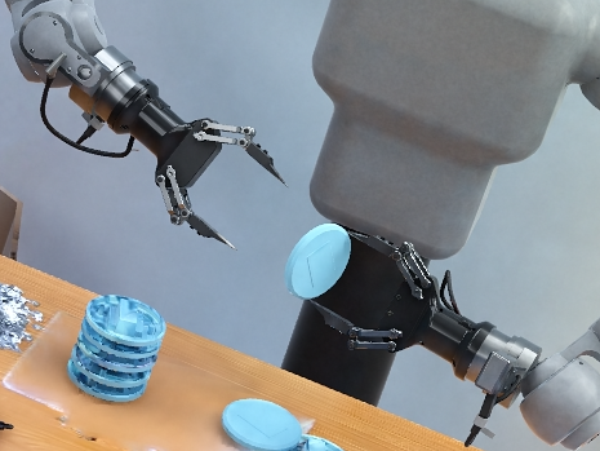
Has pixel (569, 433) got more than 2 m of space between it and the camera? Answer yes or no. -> yes
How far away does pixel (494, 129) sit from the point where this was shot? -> about 3.83 m
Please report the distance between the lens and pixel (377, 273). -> about 3.99 m
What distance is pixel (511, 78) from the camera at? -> about 3.80 m
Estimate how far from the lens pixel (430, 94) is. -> about 3.83 m
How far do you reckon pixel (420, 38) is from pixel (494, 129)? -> about 0.14 m
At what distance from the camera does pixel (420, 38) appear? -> about 3.81 m
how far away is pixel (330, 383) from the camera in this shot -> about 4.06 m
